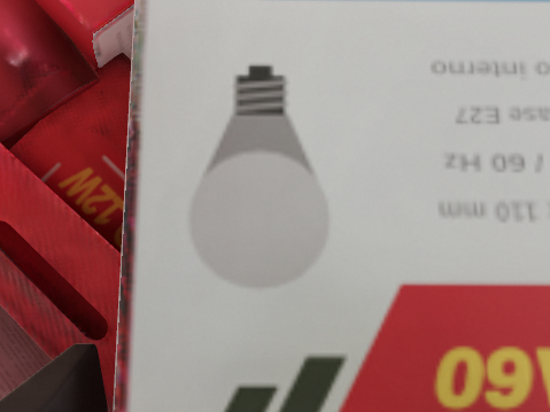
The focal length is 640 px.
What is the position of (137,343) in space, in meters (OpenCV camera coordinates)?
(-0.015, 0.015, 0.068)

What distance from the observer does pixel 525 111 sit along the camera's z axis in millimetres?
74

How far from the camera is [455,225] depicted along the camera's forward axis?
0.234 ft

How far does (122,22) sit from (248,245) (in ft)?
0.278

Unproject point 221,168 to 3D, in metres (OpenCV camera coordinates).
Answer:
(-0.006, -0.004, 0.072)

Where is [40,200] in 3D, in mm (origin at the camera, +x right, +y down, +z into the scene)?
(-47, -1, 128)

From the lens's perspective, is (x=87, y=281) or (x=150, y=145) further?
(x=87, y=281)

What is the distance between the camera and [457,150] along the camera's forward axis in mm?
73

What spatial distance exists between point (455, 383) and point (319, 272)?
1.8 centimetres

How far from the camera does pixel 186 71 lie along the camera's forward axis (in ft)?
0.245

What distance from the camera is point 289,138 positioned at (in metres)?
0.073

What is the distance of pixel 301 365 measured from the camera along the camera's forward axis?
0.068m

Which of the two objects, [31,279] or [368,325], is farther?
[31,279]

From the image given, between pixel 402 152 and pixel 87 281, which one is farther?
pixel 87 281

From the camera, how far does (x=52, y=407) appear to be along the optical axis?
6.8 cm

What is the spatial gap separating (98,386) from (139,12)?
0.161ft

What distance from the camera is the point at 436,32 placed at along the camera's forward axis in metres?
0.076

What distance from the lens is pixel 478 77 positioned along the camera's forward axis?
0.075 meters

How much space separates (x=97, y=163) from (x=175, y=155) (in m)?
0.074
